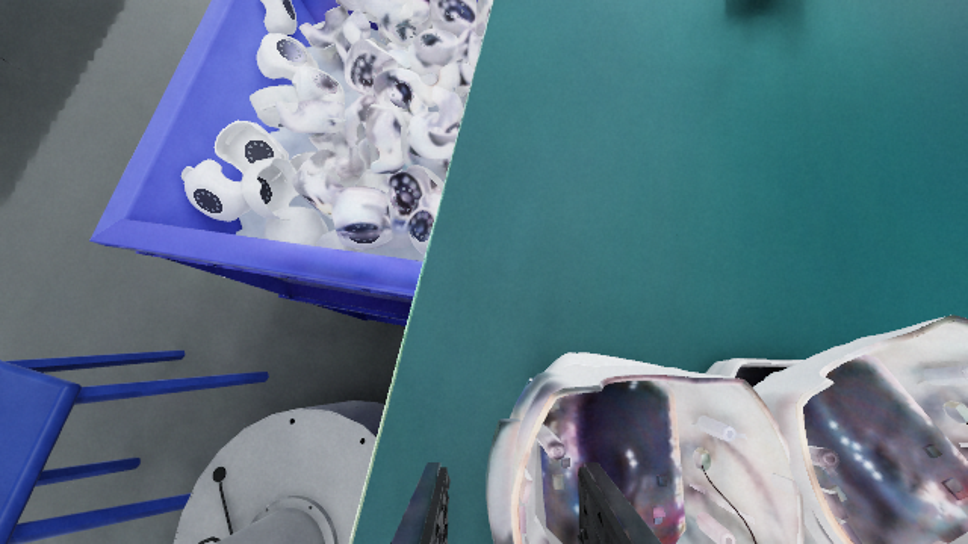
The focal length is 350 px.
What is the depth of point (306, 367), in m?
1.037
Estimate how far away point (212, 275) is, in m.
1.181
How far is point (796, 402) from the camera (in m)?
0.101
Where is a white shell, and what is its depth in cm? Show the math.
Position in the image: (387, 126)
Edges: (385, 105), (385, 173)
Span in the image = 173 − 105 = 68 px
Physical span ≈ 8.2 cm
Depth = focal length × physical span ÷ span in the image = 350 × 8.2 ÷ 68 = 42.2 cm
